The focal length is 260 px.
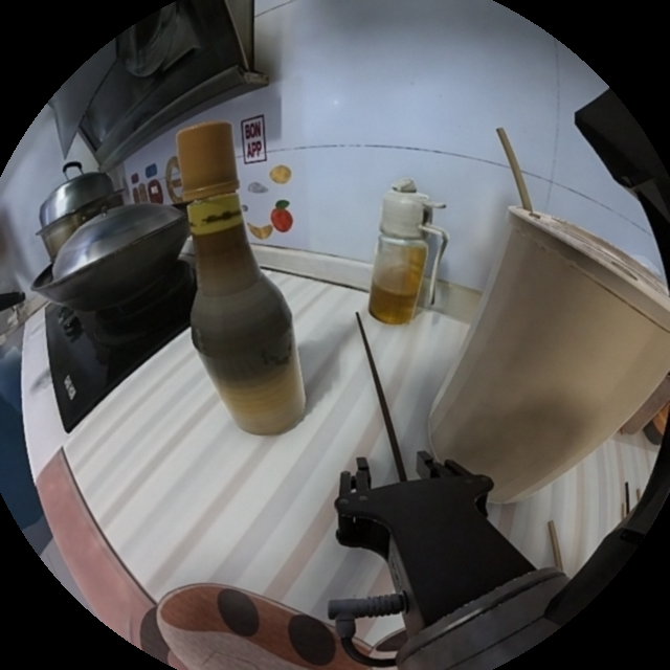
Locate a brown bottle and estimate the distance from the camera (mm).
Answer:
(225, 337), 147 mm

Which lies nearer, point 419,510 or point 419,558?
point 419,558

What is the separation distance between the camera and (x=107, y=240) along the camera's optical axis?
0.802 feet

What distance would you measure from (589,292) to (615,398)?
5.6cm

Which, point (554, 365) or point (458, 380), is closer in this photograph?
point (554, 365)

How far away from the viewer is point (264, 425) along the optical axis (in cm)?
20.4

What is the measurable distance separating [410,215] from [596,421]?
253 millimetres

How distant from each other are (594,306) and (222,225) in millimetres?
185

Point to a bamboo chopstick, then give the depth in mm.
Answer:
[519,183], 120 mm

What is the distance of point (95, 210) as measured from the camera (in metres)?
0.389

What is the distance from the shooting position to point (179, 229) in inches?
11.93

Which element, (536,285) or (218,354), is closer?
(536,285)

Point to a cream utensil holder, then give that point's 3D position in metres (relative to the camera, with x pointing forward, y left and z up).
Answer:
[529, 398], at (0.105, -0.103, -0.033)

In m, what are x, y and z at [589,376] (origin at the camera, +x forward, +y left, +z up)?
(0.073, -0.115, -0.019)

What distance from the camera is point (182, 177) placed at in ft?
0.337

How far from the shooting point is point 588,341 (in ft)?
0.231

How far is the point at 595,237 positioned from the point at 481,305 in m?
0.136

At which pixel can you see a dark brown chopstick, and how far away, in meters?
(389, 426), 0.223 meters

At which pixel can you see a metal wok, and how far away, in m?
[106, 283], 0.233 m

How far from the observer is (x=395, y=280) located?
0.992 feet

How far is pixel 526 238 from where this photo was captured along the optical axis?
0.310 ft

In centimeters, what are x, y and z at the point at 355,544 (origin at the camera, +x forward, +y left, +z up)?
(9.8, -1.0, -10.6)
